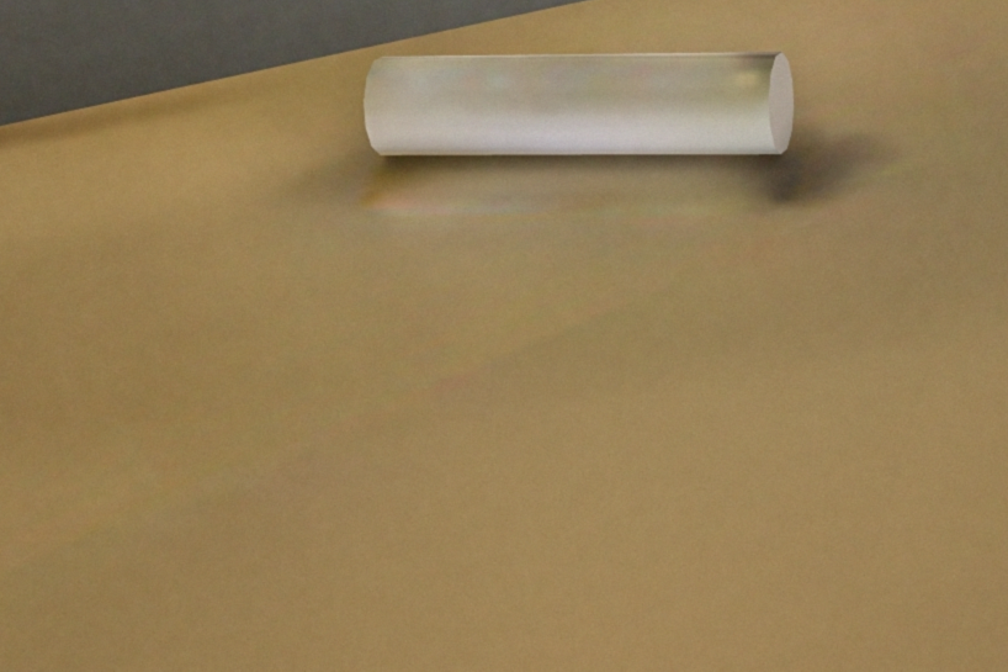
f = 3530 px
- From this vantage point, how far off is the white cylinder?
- about 49.0 cm
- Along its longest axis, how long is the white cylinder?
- about 6.0 cm
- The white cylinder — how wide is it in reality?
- about 1.4 cm
